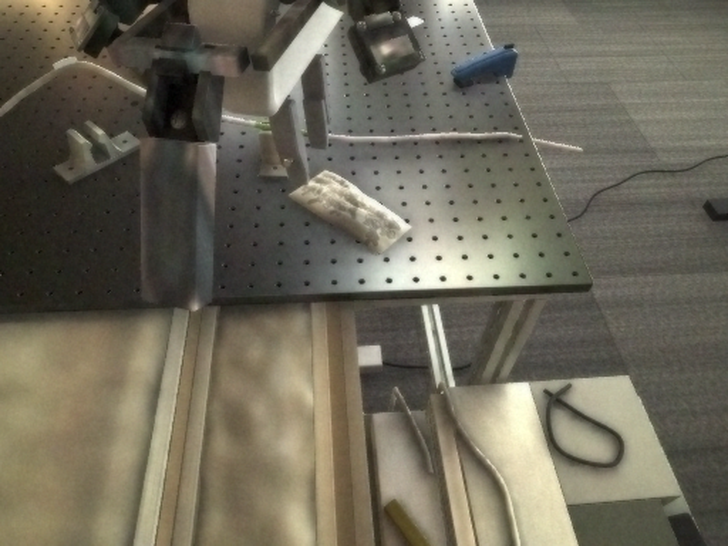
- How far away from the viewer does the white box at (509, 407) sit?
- 719 mm
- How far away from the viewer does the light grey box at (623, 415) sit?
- 716 mm
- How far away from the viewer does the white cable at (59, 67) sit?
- 516 mm
